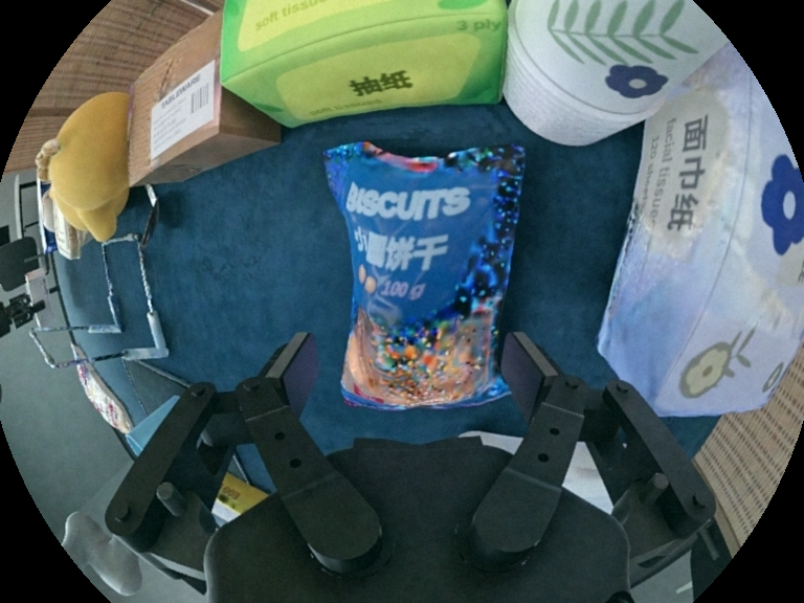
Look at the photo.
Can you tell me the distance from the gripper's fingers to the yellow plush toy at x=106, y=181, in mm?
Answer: around 264 millimetres
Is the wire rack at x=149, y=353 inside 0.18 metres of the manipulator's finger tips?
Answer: no
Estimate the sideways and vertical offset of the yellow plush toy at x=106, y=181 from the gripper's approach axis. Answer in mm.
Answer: 237 millimetres left and 109 millimetres up
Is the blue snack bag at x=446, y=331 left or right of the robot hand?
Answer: right
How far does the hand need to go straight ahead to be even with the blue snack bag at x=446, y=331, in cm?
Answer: around 1.1 centimetres
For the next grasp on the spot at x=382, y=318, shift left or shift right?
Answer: left
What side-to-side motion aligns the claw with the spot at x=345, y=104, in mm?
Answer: 34 millimetres left
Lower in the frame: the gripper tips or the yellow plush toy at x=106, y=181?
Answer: the gripper tips
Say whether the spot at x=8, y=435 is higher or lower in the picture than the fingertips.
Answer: lower
